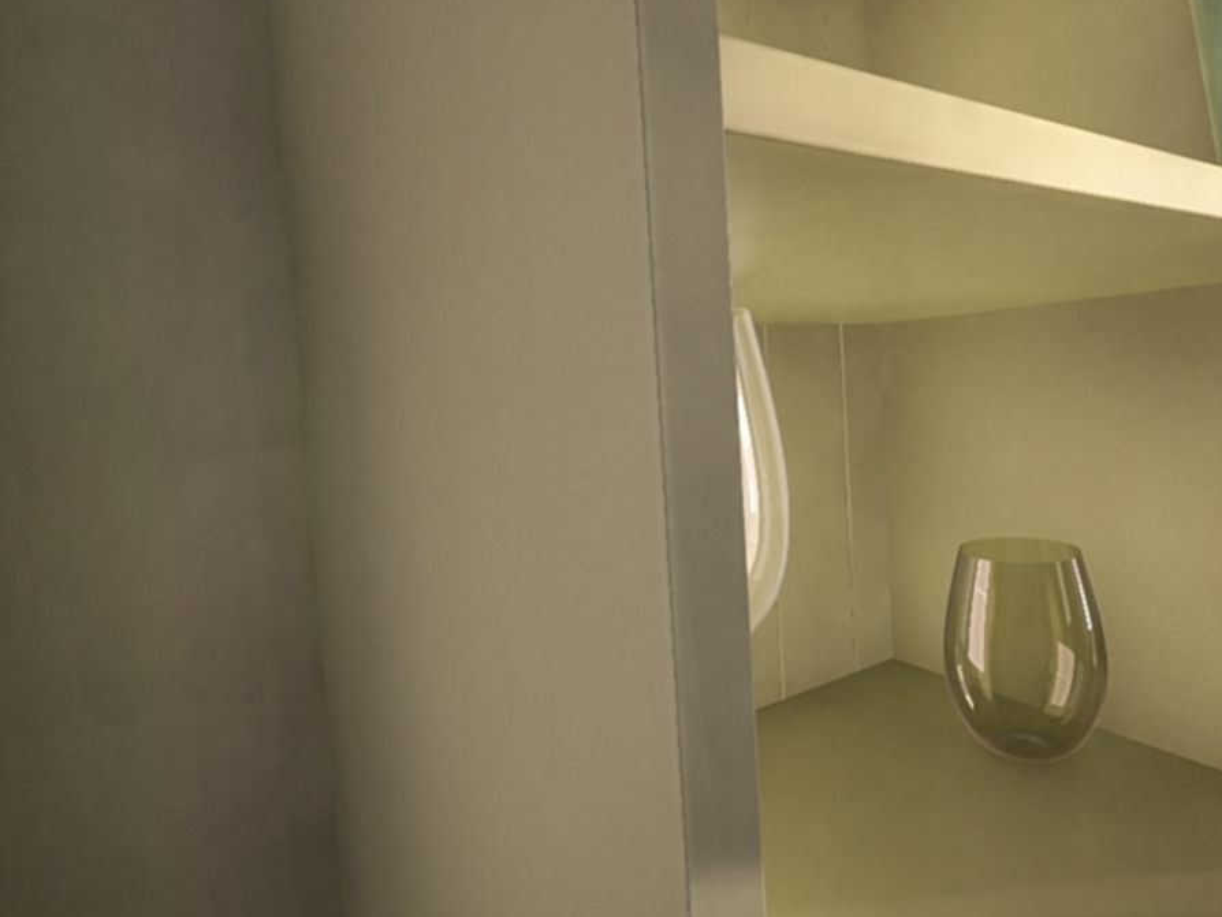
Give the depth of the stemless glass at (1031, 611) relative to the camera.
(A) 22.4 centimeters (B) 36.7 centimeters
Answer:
B
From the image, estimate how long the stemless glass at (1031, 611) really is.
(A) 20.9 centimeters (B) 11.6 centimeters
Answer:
B
